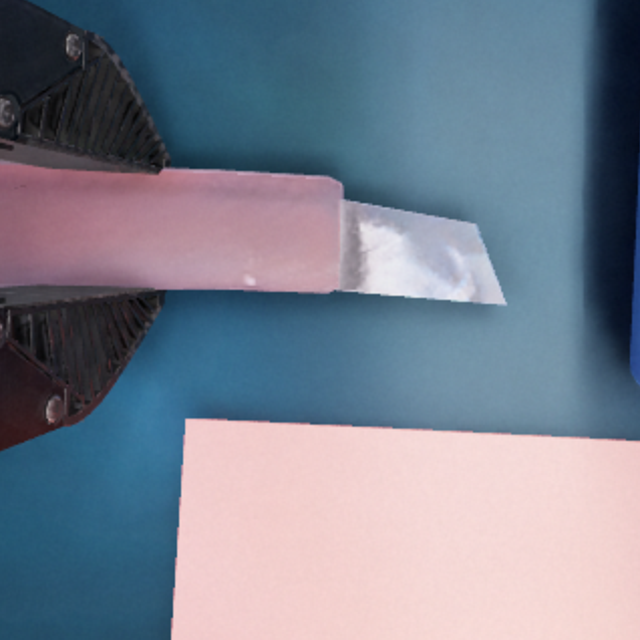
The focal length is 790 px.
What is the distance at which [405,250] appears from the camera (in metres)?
0.18

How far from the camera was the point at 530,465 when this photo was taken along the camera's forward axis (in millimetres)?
200

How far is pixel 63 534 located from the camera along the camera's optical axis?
0.22 metres

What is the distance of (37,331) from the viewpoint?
15.1 cm

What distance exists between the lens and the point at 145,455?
0.698 feet

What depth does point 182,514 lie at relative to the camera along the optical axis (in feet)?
0.69

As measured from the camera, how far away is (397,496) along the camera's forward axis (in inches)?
8.05

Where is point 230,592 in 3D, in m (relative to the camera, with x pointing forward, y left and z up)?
(0.211, 0.021, -0.066)

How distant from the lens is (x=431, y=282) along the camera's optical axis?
18.5cm

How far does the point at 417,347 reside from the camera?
0.20 meters
